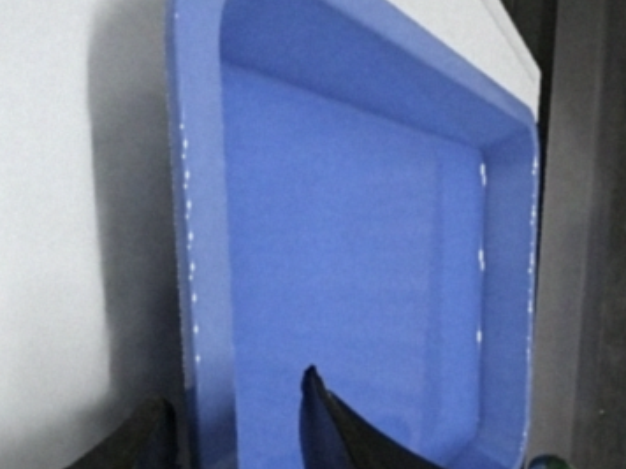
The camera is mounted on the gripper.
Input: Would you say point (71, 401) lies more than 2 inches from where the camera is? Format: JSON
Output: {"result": true}
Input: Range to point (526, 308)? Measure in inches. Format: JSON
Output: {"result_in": 13.5}
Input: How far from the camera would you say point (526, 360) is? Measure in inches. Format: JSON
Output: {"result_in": 13.4}
